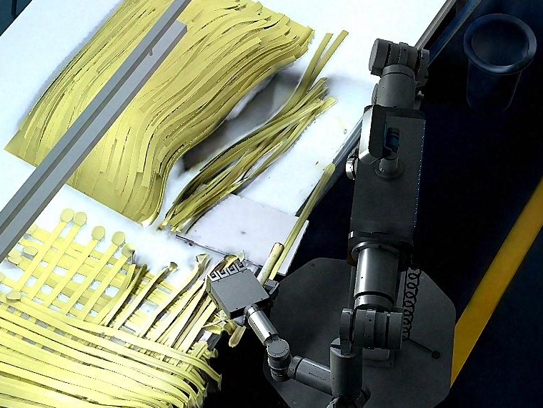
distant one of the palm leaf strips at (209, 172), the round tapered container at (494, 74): the round tapered container
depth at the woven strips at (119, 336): 4.13 m
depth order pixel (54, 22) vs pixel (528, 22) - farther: pixel (528, 22)
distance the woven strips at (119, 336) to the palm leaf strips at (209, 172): 0.61 m
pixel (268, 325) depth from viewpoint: 3.78 m
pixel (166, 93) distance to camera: 4.38 m
